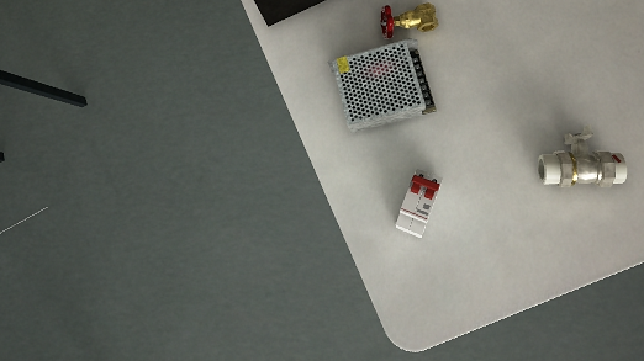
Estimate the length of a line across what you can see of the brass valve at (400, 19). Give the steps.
Actual span ≈ 7.8 cm
Endpoints: (380, 23), (435, 13)
Span in the image = √((435 - 380)² + (23 - 13)²) = 56 px
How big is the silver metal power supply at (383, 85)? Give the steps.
Actual span ≈ 12.5 cm
Endpoints: (340, 97), (425, 74)
Span in the image = √((425 - 340)² + (97 - 74)²) = 88 px
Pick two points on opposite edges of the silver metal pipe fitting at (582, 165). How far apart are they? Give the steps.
Actual span ≈ 5.9 cm
Endpoints: (582, 134), (582, 183)
Span in the image = 183 - 134 = 49 px
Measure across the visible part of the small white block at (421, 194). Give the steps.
Actual span ≈ 8.0 cm
Endpoints: (407, 232), (429, 173)
Span in the image = √((429 - 407)² + (232 - 173)²) = 63 px
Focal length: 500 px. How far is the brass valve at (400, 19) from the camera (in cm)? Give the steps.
Depth = focal length · actual span / span in the image = 500 · 7.8 / 56 = 69.6 cm
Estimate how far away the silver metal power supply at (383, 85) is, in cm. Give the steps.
Depth = focal length · actual span / span in the image = 500 · 12.5 / 88 = 71.0 cm
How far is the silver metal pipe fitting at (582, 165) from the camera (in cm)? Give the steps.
Depth = focal length · actual span / span in the image = 500 · 5.9 / 49 = 60.2 cm
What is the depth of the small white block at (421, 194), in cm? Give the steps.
Depth = focal length · actual span / span in the image = 500 · 8.0 / 63 = 63.5 cm
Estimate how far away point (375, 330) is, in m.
1.312
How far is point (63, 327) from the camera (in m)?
1.528
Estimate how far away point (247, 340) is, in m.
1.384
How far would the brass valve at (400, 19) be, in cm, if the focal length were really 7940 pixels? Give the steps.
Depth = focal length · actual span / span in the image = 7940 · 7.8 / 56 = 1105.9 cm
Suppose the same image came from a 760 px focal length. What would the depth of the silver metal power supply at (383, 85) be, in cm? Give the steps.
Depth = focal length · actual span / span in the image = 760 · 12.5 / 88 = 108.0 cm
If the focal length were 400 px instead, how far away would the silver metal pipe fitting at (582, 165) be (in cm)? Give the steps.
Depth = focal length · actual span / span in the image = 400 · 5.9 / 49 = 48.2 cm
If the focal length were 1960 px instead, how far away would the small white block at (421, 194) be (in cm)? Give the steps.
Depth = focal length · actual span / span in the image = 1960 · 8.0 / 63 = 248.9 cm
